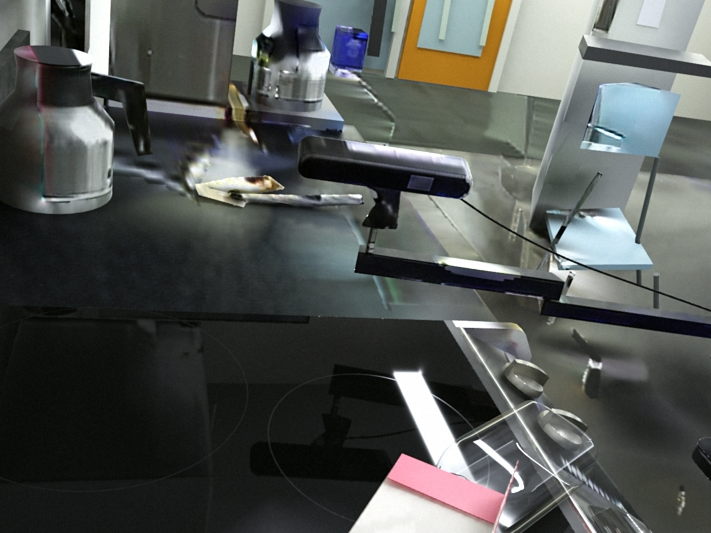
Which one's nearer, pixel (242, 132) or pixel (35, 340)?
Pixel (35, 340).
Say whether pixel (474, 295) sits closer to the lens than pixel (45, 336) does. Reply YES or NO.
NO.
Check whether the distance from the camera to pixel (229, 16) is below 90 centimetres. Reply YES or NO.
NO.
Say how far pixel (251, 214) is from pixel (474, 295). Roughly is fine.
About 34 centimetres.
Find the distance between pixel (155, 147) and the camera. Roughly is fine.
About 122 centimetres.
distance from camera to pixel (251, 214)? Roughly is fine.
About 105 centimetres.
Not the pixel distance, the real one: how far is pixel (229, 16) from pixel (45, 336)? Roughly is fine.
About 84 centimetres.
